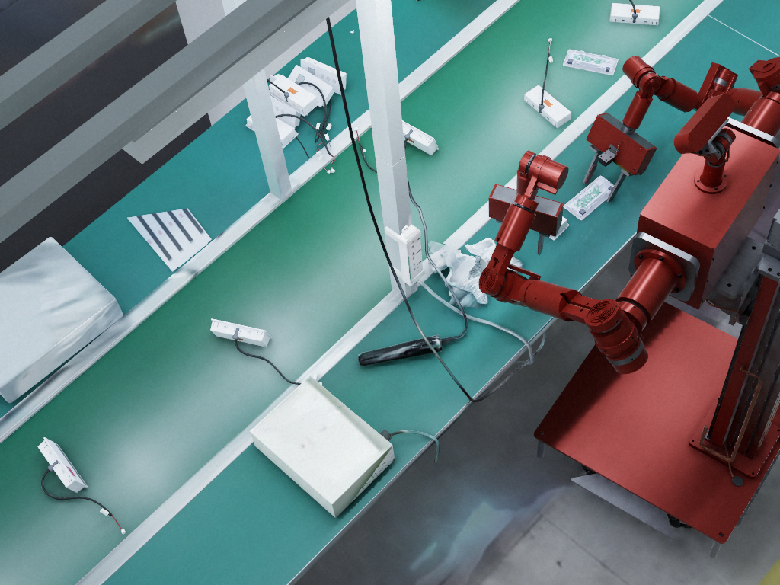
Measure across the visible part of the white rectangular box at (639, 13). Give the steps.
True size ≈ 13.1 cm
Edge pixels: (610, 12), (658, 15)
Size in the image = √((658 − 610)² + (15 − 12)²) = 48 px
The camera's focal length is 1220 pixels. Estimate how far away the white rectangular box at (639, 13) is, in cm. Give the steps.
Distance from the camera = focal length × true size ÷ size in the image = 1220 × 13.1 ÷ 48 = 333.0 cm
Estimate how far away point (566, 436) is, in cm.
327.8
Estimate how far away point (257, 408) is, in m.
2.828
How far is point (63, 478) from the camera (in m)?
2.711
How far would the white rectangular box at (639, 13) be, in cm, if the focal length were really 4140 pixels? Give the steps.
Distance from the camera = focal length × true size ÷ size in the image = 4140 × 13.1 ÷ 48 = 1129.9 cm
